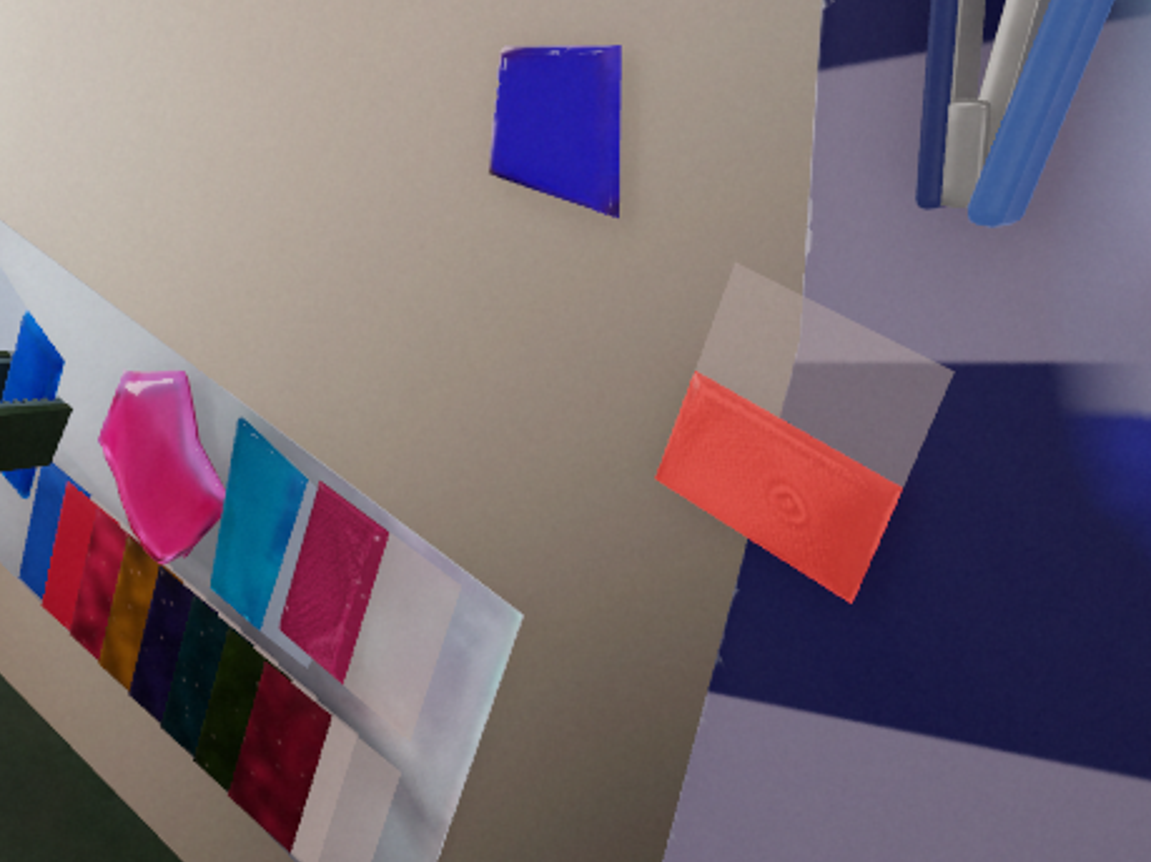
For a two-finger grasp, how wide is the red-orange packet at (791,474)? [cm] roughly 6.1 centimetres
How long is the pink packet at (159,429) physically? [cm] roughly 7.1 centimetres
Seen from the camera, which is farther off, the blue packet at (11,329) or the blue stapler at (1044,56)? the blue packet
Work out how far the red-orange packet at (791,474) is from the camera's viewpoint. [cm] roughly 37.0 centimetres
